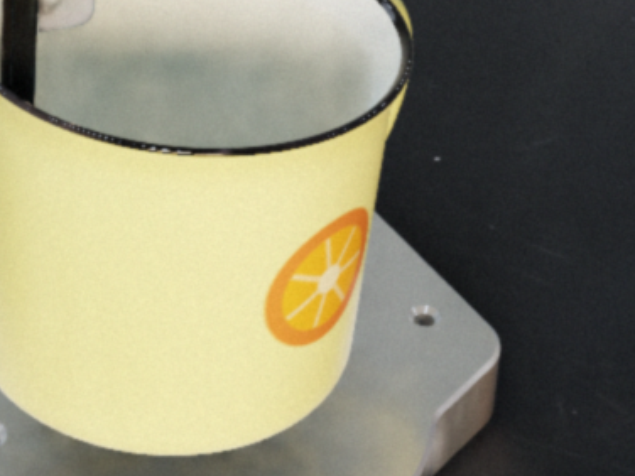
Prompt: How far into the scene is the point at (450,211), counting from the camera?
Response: 73.2 cm

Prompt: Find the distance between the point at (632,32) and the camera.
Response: 81.4 cm

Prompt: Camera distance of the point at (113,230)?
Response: 54.1 cm

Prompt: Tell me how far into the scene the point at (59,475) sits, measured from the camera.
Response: 60.6 cm

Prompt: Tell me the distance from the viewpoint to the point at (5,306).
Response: 57.0 cm

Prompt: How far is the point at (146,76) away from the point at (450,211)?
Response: 14.2 cm

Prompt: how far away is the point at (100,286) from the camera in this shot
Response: 55.0 cm

